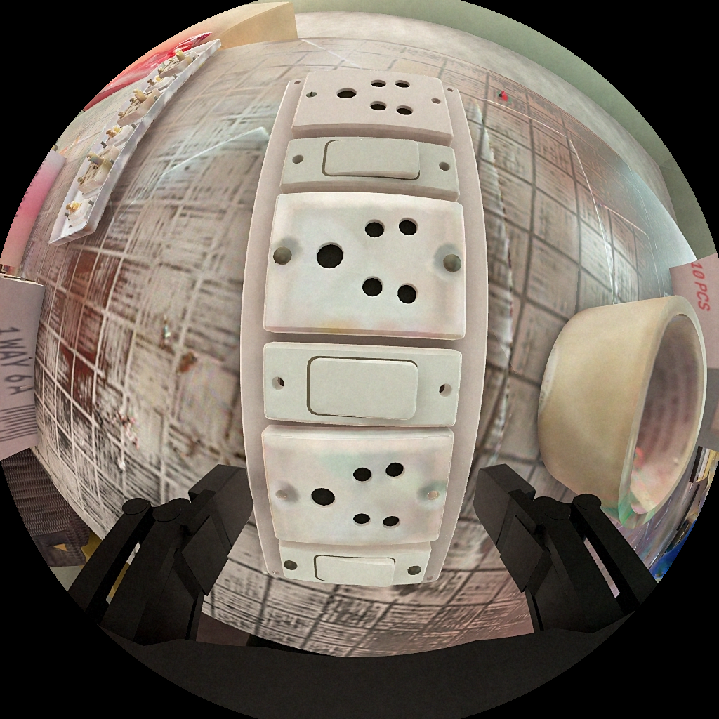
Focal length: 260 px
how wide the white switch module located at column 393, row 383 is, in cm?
2.2cm
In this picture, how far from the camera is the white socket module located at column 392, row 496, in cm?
7.0cm
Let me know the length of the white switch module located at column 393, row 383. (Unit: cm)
5.6cm
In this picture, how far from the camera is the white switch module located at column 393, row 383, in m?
0.066m
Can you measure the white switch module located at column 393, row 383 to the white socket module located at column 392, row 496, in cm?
3.6cm
